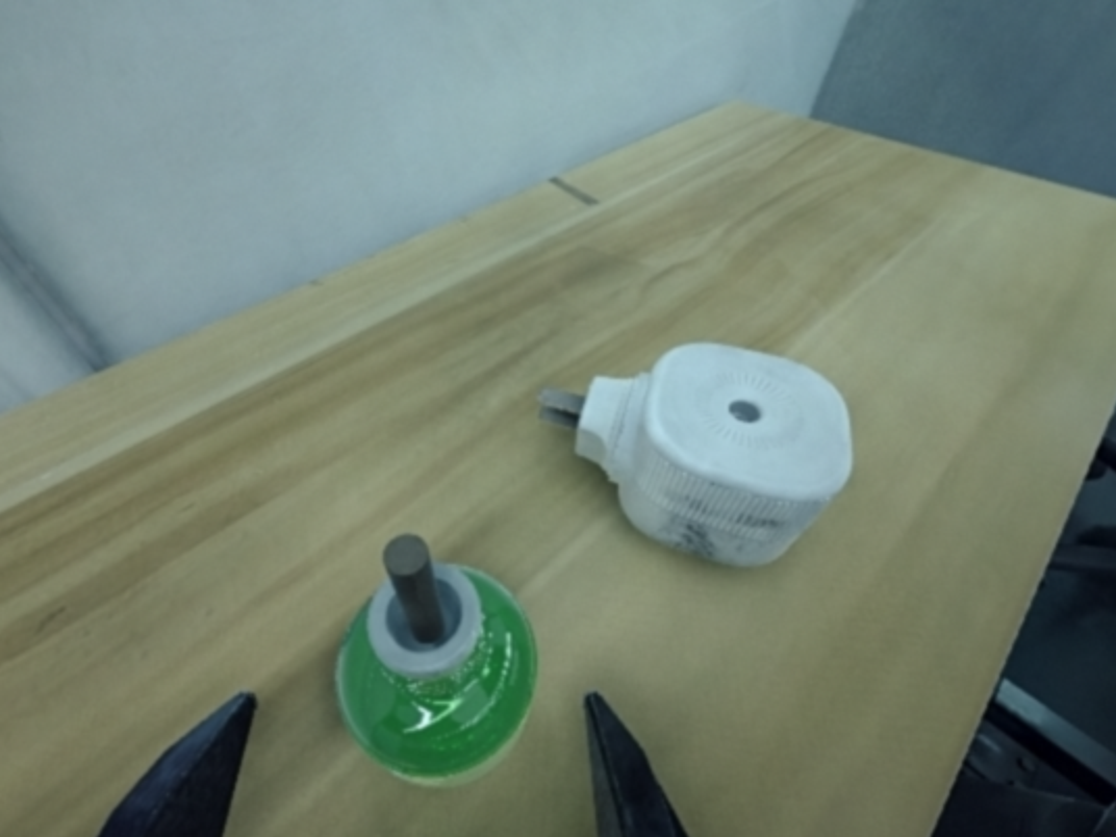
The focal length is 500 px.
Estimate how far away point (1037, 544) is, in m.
0.16
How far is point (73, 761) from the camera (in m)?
0.12
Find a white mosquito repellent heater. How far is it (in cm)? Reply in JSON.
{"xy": [723, 454], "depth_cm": 12.9}
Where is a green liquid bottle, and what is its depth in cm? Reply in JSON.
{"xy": [461, 633], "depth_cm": 9.0}
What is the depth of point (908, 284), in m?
0.25
